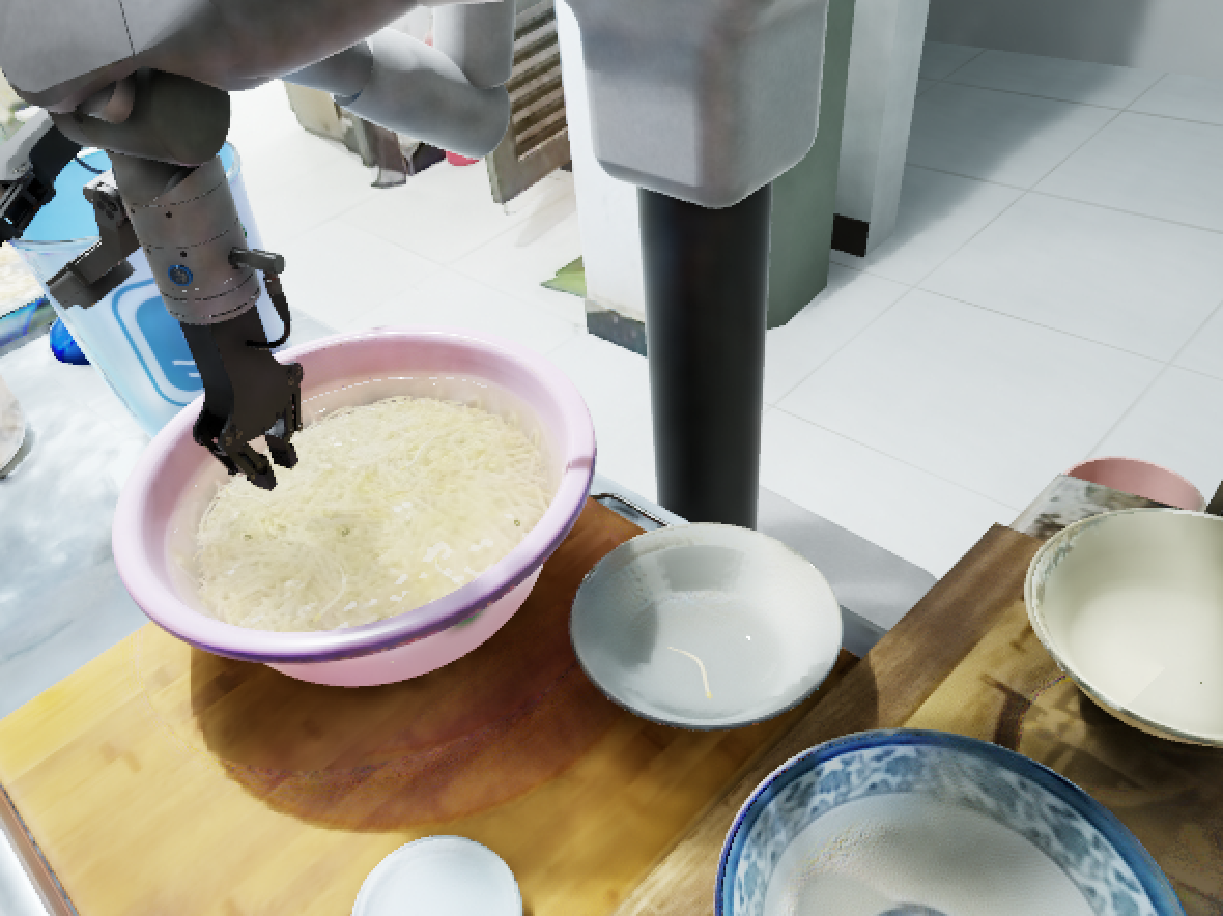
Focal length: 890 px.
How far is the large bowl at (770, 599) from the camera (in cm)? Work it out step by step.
True span ≈ 17.2 cm
Opposite edges: (567, 626), (843, 626)
Span in the image = 843 - 567 = 276 px
Distance from the camera = focal length × true span / span in the image = 890 × 17.2 / 276 = 55.5 cm
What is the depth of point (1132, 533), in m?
0.56
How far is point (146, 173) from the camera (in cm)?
46.4
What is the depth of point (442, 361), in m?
0.75
